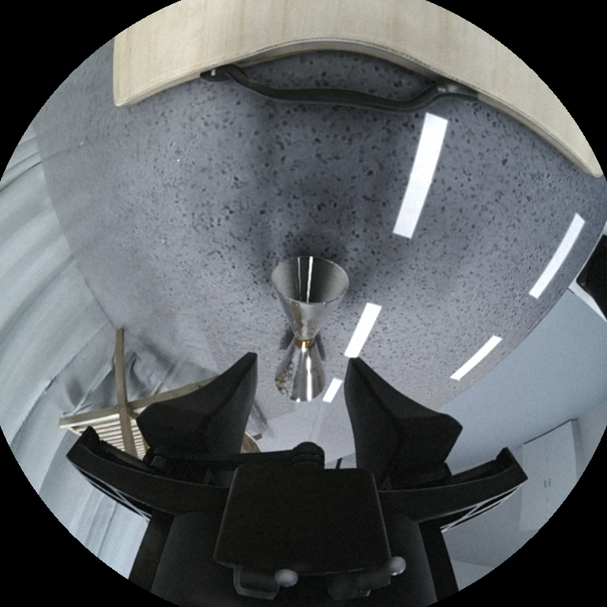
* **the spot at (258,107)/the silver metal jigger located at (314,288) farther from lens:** The silver metal jigger located at (314,288)
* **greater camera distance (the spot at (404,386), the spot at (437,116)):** The spot at (404,386)
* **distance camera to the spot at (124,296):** 11 inches
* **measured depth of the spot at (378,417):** 3 inches
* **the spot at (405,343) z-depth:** 6 inches
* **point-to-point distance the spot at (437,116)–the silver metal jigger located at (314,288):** 5 inches
